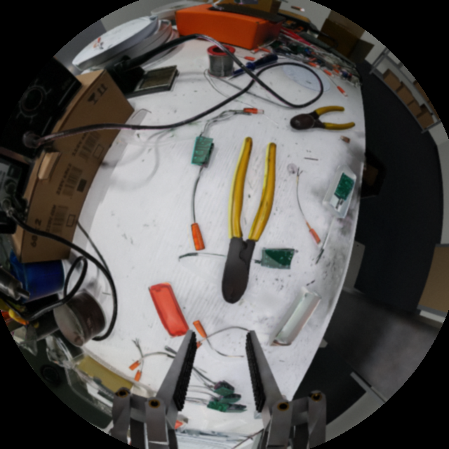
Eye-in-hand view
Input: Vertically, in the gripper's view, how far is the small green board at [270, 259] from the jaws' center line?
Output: 6.8 centimeters up.
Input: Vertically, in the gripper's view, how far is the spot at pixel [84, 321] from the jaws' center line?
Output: 1.9 centimeters down.
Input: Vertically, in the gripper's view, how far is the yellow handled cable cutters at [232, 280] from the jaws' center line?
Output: 4.5 centimeters up.
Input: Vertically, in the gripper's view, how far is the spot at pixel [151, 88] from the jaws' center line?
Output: 32.1 centimeters up.
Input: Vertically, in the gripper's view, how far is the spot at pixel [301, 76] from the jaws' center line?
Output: 38.7 centimeters up.
